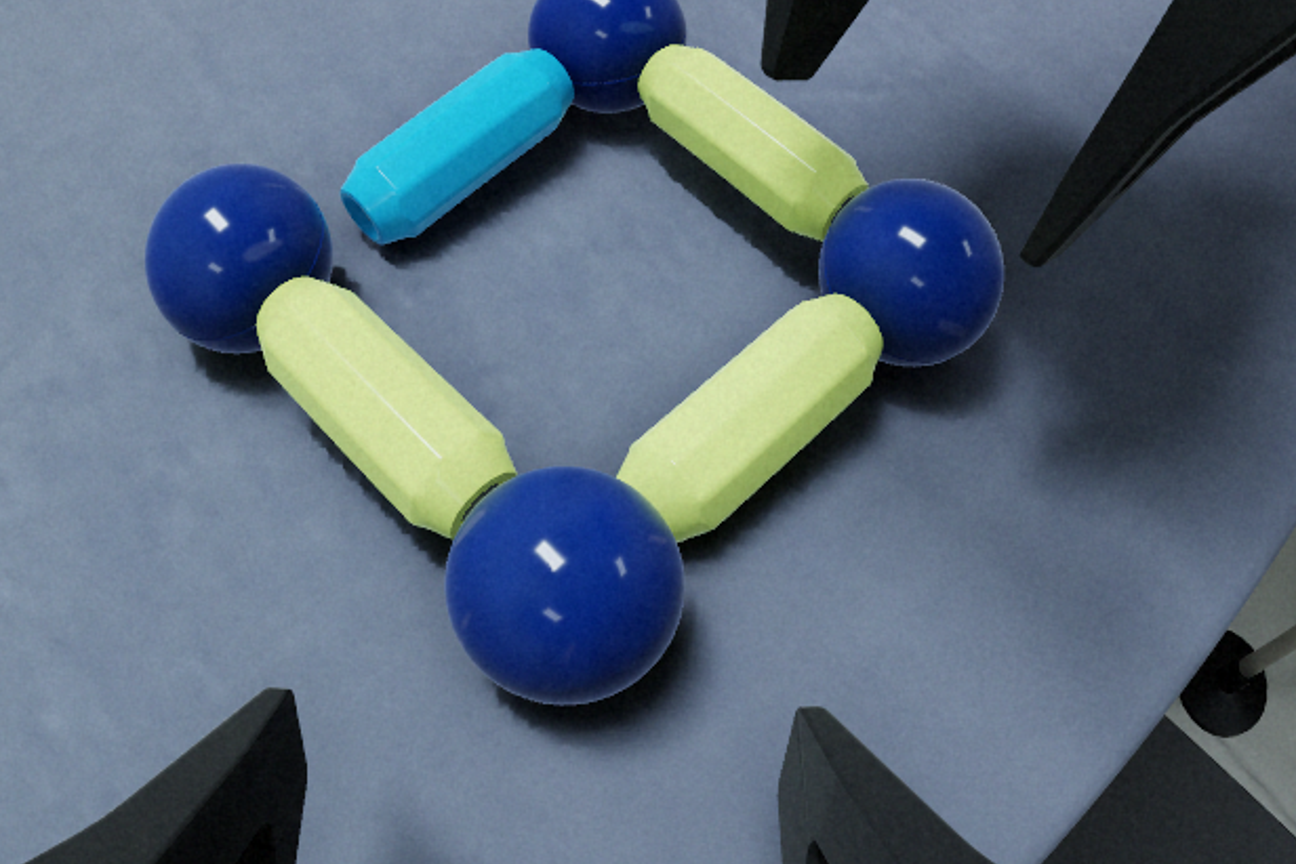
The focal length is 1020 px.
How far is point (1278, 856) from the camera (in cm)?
59.0
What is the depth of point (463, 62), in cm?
23.1
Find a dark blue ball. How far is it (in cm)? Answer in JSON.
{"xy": [524, 583], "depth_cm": 13.0}
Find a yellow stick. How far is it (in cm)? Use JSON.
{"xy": [771, 427], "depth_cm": 15.9}
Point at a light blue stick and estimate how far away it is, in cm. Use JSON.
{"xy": [512, 108], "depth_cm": 19.3}
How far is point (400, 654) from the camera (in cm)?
15.8
